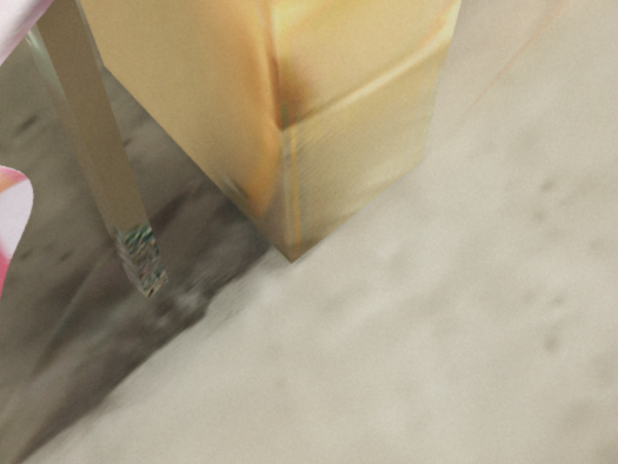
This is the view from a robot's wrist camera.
1. Estimate the depth separation of pixel (205, 120) relative to pixel (325, 86). Answer in centimeters. Digits only.
23.1
2. Say whether pixel (419, 34) is located less than 150 cm from the camera that shot this.
yes
3. Pick the farther one: pixel (18, 199) or pixel (283, 32).
pixel (283, 32)
4. Would you say pixel (298, 186) lies more than 200 cm from where the camera is?
no
5. Depth of pixel (293, 58) from the viewer in centimeters? Digits only.
89.6
6. What's the spatial distance between pixel (293, 58) and pixel (298, 186) in centimeters? Digits only.
28.8
